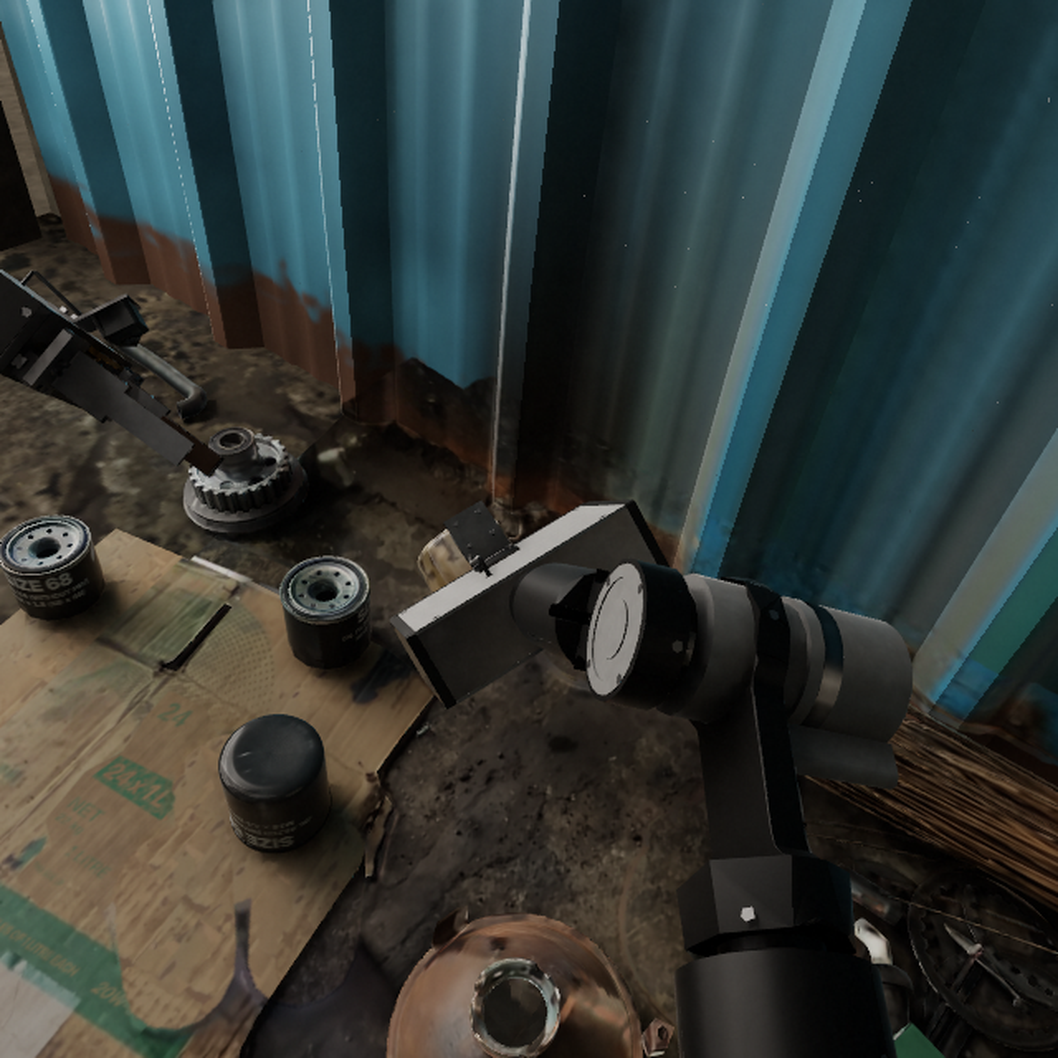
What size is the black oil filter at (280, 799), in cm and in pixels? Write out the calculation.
Physical size: about 9.1 cm
Endpoints: (260, 717), (293, 849)
Size in pixels = sqrt((293 - 260)^2 + (849 - 717)^2) = 136 px
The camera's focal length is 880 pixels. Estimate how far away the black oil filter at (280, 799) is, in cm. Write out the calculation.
Depth = focal length * physical size / size in pixels = 880 * 9.1 / 136 = 58.9 cm
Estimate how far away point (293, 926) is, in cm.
55.0
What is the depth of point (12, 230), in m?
1.123
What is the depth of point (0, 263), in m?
1.102
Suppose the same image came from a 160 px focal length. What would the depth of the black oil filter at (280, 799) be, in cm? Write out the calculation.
Depth = focal length * physical size / size in pixels = 160 * 9.1 / 136 = 10.7 cm
